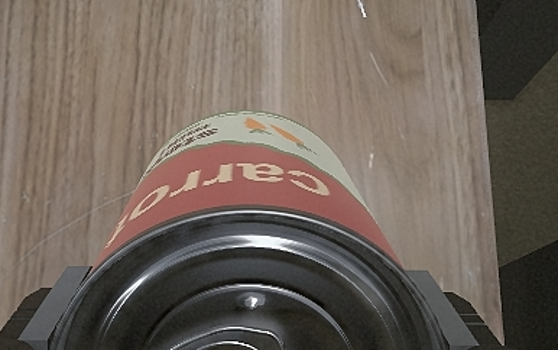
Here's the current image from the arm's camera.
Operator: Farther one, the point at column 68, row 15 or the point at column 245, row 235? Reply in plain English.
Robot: Of the point at column 68, row 15 and the point at column 245, row 235, the more distant from the viewpoint is the point at column 68, row 15.
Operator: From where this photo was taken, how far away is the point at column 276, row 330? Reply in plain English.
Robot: The distance from the camera to the point at column 276, row 330 is 114 mm.
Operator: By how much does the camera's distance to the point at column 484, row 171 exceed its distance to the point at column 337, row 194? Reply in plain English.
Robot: Relative to the point at column 337, row 194, the point at column 484, row 171 is further back by 234 mm.
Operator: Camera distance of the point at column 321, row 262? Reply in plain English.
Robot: The distance from the camera to the point at column 321, row 262 is 110 mm.
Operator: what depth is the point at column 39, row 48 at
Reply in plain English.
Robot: The estimated depth of the point at column 39, row 48 from the camera is 373 mm.
